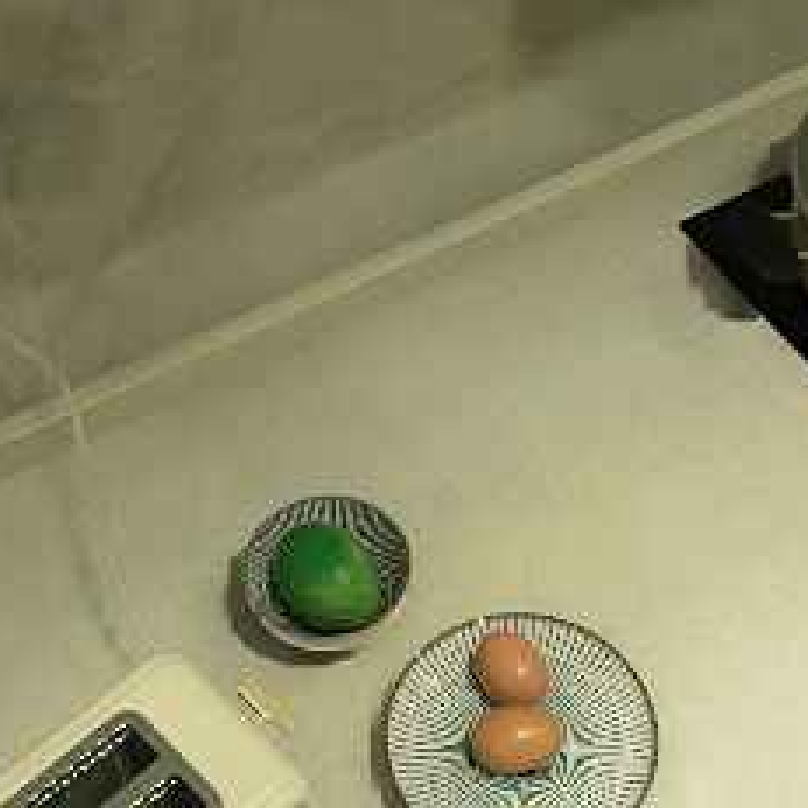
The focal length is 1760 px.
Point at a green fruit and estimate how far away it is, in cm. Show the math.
Location: (320, 592)
Edges: (297, 608), (359, 546)
Apparent size = √((359 − 297)² + (608 − 546)²) = 88 px
Physical size ≈ 5.9 cm
Depth = focal length × physical size ÷ apparent size = 1760 × 5.9 ÷ 88 = 118.0 cm
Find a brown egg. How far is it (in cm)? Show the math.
Location: (522, 750)
Edges: (476, 757), (555, 718)
Apparent size = √((555 − 476)² + (757 − 718)²) = 88 px
Physical size ≈ 5.7 cm
Depth = focal length × physical size ÷ apparent size = 1760 × 5.7 ÷ 88 = 114.0 cm
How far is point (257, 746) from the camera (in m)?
1.003
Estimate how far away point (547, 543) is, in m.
1.283
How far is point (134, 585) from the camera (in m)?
1.246
